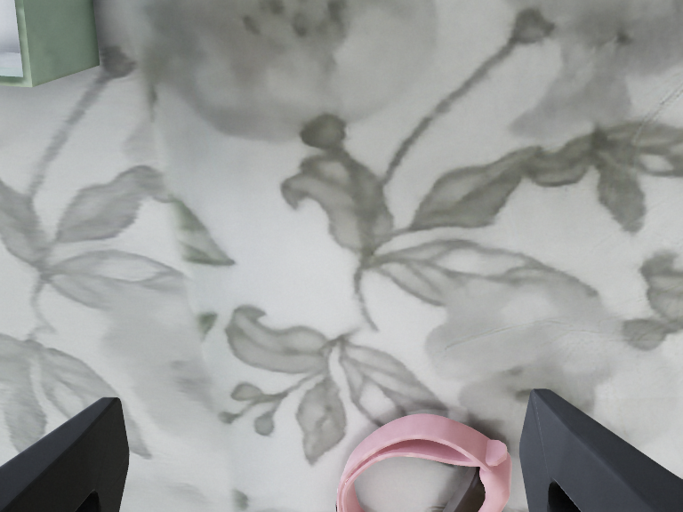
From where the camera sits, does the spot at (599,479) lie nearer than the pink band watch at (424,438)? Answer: Yes
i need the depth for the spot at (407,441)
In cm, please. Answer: 22.1
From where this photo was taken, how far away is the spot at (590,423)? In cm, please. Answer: 9.4
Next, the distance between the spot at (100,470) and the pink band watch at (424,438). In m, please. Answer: 0.129
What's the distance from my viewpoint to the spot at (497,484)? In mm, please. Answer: 207
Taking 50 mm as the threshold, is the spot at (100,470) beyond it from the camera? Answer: Yes
